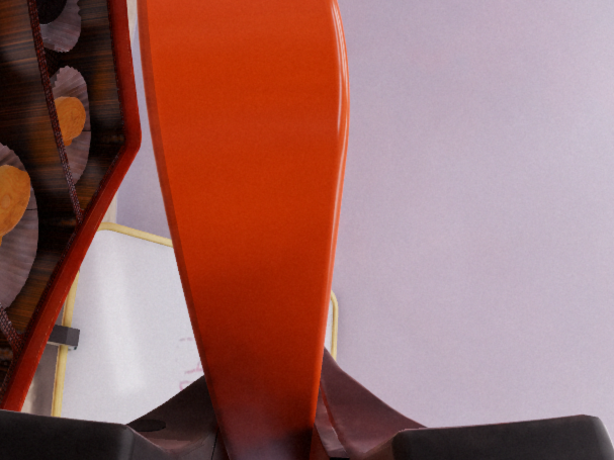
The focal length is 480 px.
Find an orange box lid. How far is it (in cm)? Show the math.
Position in the image: (261, 238)
Opposite edges: (167, 217), (341, 198)
Apparent span = sqrt((341 - 167)^2 + (217 - 198)^2) = 175 px
Actual span ≈ 1.6 cm
Distance from the camera = focal length * actual span / apparent span = 480 * 1.6 / 175 = 4.4 cm
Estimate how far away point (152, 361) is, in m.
0.371
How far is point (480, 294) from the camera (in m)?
0.545
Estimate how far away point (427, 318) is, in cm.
54.7
